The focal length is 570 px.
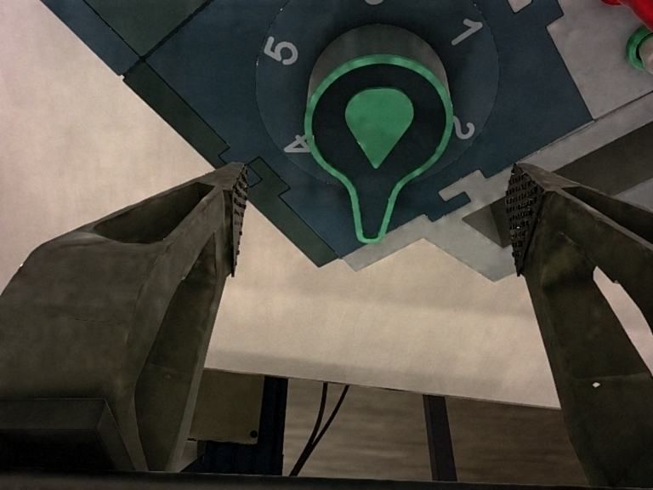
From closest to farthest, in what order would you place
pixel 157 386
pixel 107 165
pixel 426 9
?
pixel 157 386, pixel 426 9, pixel 107 165

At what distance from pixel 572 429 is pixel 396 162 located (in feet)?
0.282

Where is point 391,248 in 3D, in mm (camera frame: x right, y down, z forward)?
(25, 1, 218)

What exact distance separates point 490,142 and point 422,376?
26.8cm

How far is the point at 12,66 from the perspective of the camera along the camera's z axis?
26.7cm

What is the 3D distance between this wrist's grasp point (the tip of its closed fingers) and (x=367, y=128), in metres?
0.018

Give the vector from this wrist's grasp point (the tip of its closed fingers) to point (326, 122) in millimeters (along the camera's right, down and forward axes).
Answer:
(-14, -17, 9)

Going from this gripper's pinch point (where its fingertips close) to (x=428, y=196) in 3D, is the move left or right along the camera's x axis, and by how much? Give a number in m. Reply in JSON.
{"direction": "right", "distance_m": 0.023}

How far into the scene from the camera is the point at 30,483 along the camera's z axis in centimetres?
7.1

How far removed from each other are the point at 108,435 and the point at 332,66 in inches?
4.29

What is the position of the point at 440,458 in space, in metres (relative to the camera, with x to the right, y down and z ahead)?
(0.257, 0.478, 1.275)

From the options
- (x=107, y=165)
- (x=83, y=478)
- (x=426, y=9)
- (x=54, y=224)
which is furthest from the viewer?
(x=54, y=224)

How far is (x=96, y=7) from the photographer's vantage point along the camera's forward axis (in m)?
0.161

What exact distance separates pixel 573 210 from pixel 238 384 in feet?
1.859

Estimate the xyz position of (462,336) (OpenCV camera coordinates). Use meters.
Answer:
(0.093, 0.062, 0.388)

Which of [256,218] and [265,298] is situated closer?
[256,218]

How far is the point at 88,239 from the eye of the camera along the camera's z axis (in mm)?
93

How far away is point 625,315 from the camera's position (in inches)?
14.56

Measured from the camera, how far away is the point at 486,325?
1.247 ft

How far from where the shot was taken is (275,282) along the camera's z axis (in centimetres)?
35.8

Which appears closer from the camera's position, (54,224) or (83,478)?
(83,478)

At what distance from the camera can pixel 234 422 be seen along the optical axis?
60.2 cm

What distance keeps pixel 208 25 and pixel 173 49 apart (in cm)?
1.4

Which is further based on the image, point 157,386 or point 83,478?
point 157,386

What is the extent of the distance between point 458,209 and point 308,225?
0.181 ft

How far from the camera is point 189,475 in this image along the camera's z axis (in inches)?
2.87

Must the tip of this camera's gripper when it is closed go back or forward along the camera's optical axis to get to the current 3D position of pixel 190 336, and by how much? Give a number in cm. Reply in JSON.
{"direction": "back", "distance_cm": 2.4}
